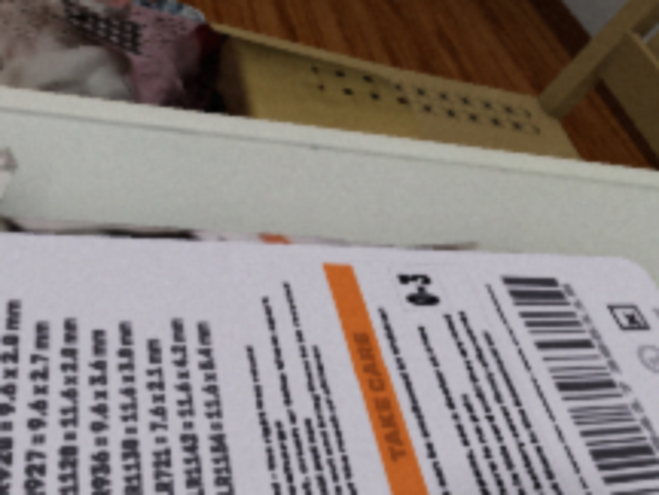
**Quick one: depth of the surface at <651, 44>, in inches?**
33.3 inches

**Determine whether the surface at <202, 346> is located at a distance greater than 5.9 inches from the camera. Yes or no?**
No

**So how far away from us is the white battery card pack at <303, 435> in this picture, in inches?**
3.5 inches

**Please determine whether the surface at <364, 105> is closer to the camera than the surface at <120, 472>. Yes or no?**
No

